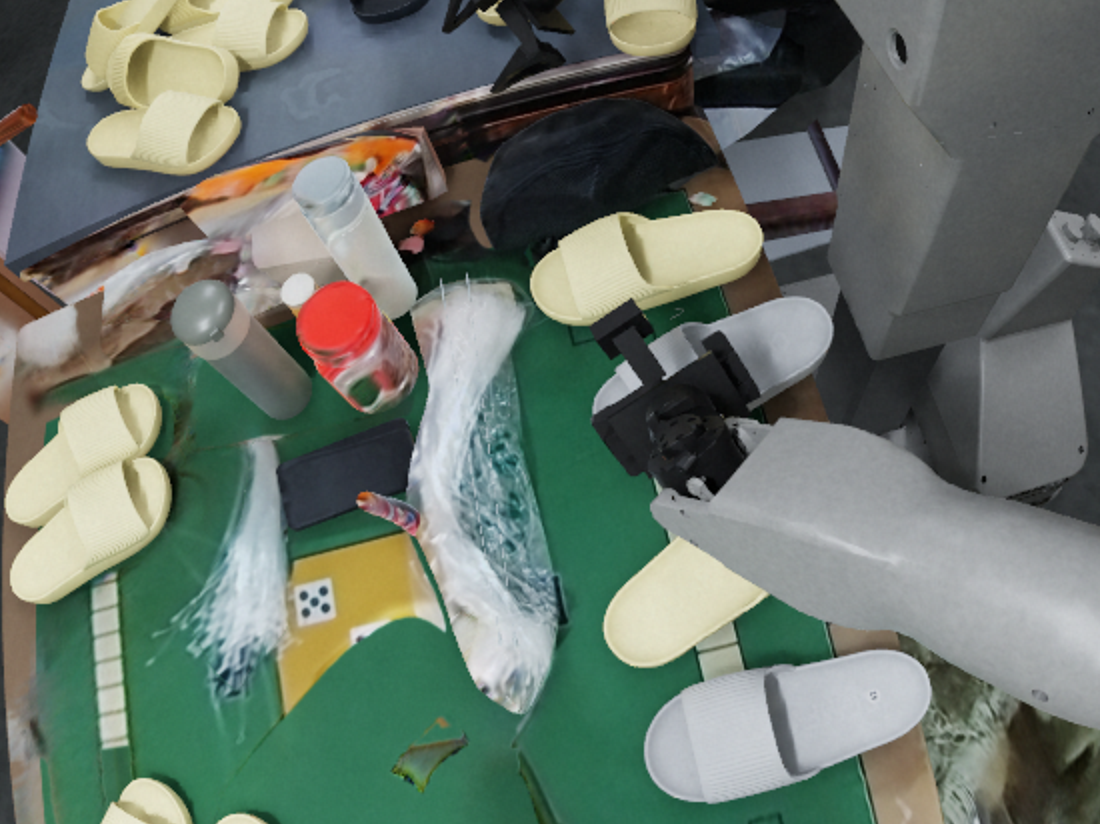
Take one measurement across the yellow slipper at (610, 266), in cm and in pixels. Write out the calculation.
Actual size: about 25.8 cm
Edge pixels: (532, 291), (757, 222)
Apparent size = sqrt((757 - 532)^2 + (291 - 222)^2) = 235 px
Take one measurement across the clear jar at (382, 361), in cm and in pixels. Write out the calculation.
Actual size: about 8.7 cm
Edge pixels: (342, 395), (406, 342)
Apparent size = sqrt((406 - 342)^2 + (395 - 342)^2) = 83 px
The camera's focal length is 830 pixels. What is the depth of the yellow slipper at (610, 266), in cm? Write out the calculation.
Distance from the camera = focal length * actual size / apparent size = 830 * 25.8 / 235 = 91.1 cm
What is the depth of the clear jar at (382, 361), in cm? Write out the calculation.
Distance from the camera = focal length * actual size / apparent size = 830 * 8.7 / 83 = 87.0 cm
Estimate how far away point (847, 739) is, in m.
0.683
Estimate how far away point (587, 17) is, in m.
0.901
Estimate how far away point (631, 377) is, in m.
0.794
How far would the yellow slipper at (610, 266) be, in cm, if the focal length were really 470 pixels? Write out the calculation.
Distance from the camera = focal length * actual size / apparent size = 470 * 25.8 / 235 = 51.6 cm
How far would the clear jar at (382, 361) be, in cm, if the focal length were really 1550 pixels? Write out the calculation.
Distance from the camera = focal length * actual size / apparent size = 1550 * 8.7 / 83 = 162.5 cm
